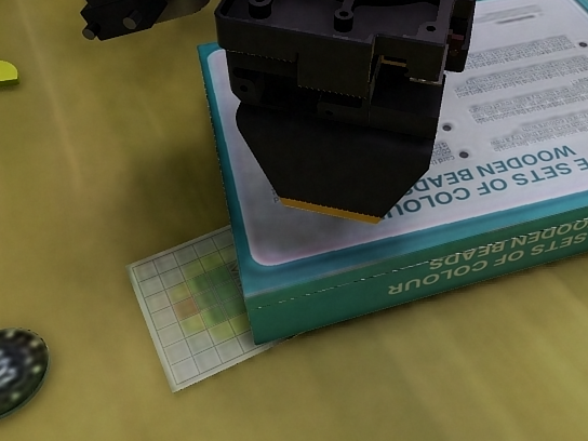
**Estimate the distance between the camera and the point at 136,189. (Unit: inches) Just the number.**
13.1

**Can you tell if the point at 401,204 is closer to the camera than the point at 423,107?**
Nope

**What's the additional depth of the teal game box at pixel 504,263 compared with the point at 243,43? (Unit: inches) Just the number.**
3.9

**Estimate the real-world distance between the teal game box at pixel 504,263 and the point at 355,348. (Unit: inches) Just the number.**
2.8

